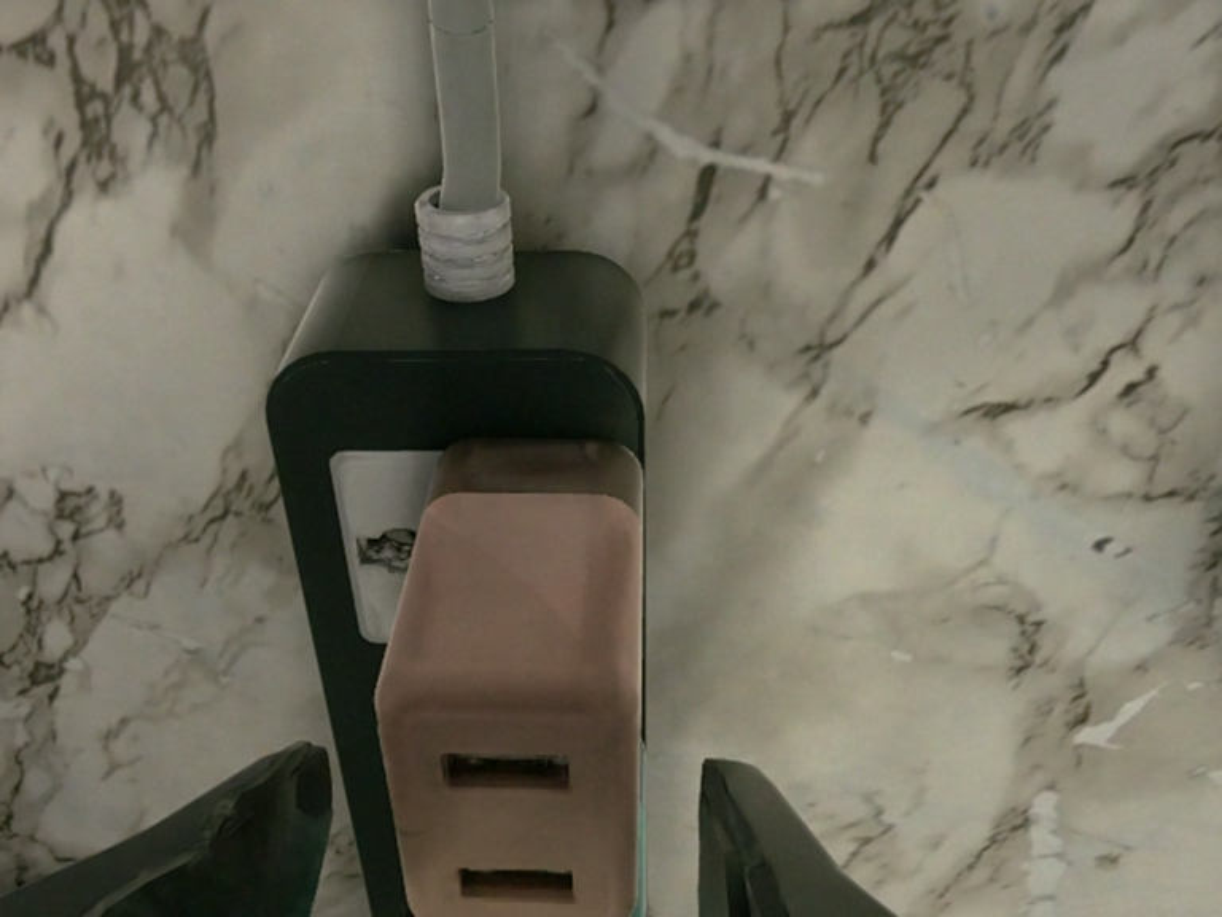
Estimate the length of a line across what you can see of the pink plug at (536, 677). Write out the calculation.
True size ≈ 2.6 cm
Edges: (380, 676), (640, 679)
Size in pixels = √((640 − 380)² + (679 − 676)²) = 260 px
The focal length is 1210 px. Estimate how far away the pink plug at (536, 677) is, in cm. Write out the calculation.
Depth = focal length × true size ÷ size in pixels = 1210 × 2.6 ÷ 260 = 12.1 cm
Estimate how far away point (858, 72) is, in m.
0.159
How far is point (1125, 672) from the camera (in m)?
0.219
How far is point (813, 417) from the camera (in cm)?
19.0
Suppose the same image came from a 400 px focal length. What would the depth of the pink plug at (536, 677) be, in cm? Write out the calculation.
Depth = focal length × true size ÷ size in pixels = 400 × 2.6 ÷ 260 = 4.0 cm
